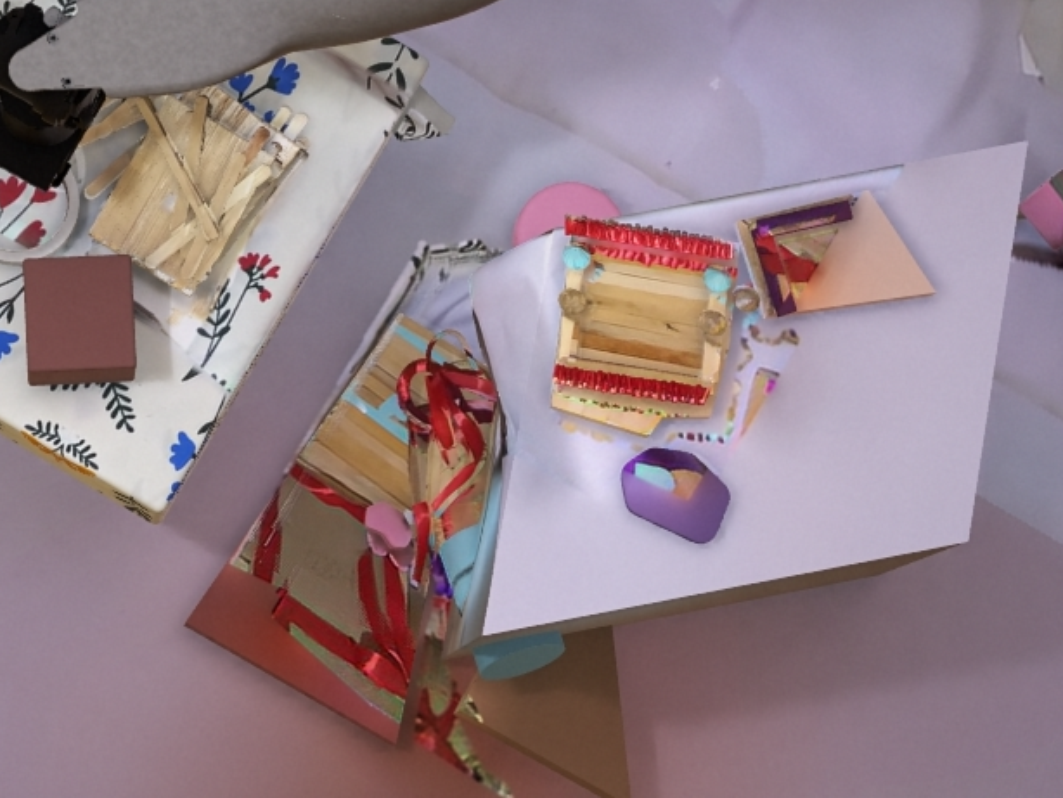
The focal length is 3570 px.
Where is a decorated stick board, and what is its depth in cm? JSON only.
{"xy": [672, 291], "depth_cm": 258.8}
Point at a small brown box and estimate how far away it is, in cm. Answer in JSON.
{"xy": [92, 345], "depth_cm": 255.4}
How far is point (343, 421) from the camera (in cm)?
281.6
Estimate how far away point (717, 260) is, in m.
2.60
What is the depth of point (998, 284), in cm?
262.0
